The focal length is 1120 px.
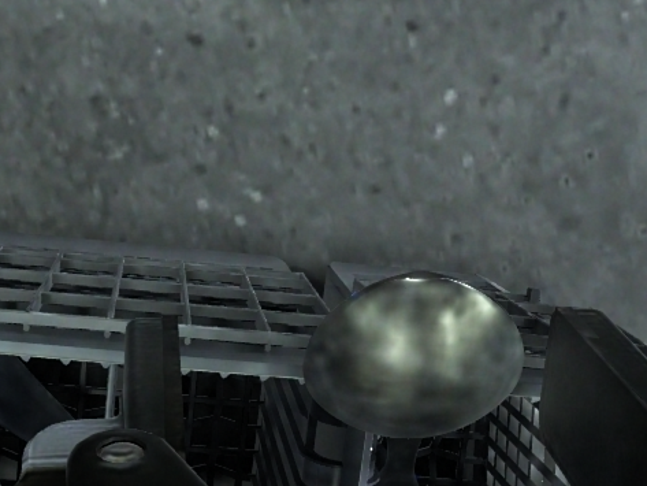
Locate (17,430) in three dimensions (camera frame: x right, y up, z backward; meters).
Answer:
(-0.078, -0.048, -0.280)

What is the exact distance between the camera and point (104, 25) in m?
0.30

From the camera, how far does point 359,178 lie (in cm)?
31.4

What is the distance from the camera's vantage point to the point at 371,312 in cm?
16.7

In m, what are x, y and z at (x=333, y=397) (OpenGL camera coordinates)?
(0.002, -0.026, -0.187)

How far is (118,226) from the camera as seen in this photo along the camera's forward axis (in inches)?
12.10

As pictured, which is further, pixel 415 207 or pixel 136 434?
pixel 415 207

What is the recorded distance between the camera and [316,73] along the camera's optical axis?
12.12 inches

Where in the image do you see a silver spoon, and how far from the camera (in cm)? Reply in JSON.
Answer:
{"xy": [402, 370], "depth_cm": 17.3}

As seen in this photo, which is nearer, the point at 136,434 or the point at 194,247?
the point at 136,434

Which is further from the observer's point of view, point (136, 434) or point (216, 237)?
point (216, 237)

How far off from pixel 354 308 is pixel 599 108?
0.17 m

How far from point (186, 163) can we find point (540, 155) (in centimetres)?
9.8

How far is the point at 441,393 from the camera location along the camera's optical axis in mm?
178

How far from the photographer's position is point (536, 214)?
0.32m

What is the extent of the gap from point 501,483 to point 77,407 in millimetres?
115

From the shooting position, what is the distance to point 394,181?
0.32 metres

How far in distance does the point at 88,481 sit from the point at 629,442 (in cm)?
7.0
